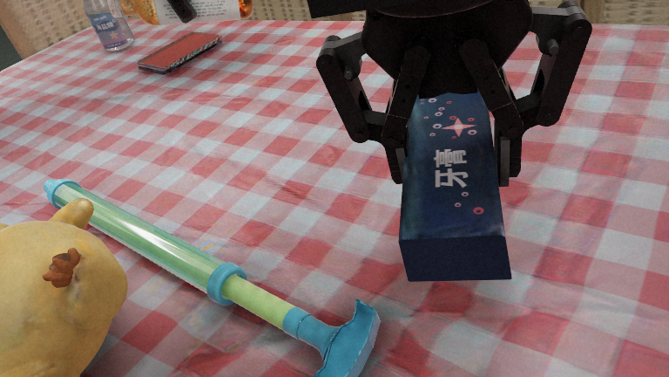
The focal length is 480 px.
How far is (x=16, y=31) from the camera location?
3.198 feet

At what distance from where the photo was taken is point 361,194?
0.43m

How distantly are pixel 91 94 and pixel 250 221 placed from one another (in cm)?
46.8

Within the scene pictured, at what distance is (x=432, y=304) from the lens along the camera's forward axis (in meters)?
0.33

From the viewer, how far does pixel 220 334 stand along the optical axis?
34.4 centimetres

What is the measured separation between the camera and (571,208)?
0.37 m

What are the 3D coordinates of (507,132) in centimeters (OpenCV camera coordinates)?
(9.6, -3.1, 26.9)

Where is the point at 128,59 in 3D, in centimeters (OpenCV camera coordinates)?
(-36.3, -22.6, 85.0)

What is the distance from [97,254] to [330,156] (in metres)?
0.25

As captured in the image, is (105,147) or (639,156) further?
(105,147)

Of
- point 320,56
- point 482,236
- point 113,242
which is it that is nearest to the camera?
point 482,236

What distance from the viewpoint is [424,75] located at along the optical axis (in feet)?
0.84

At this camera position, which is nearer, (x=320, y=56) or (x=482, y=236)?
(x=482, y=236)

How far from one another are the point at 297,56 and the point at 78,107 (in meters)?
0.34

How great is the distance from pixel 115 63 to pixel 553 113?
0.80 metres

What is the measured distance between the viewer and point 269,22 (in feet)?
2.79

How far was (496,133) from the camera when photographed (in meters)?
0.28
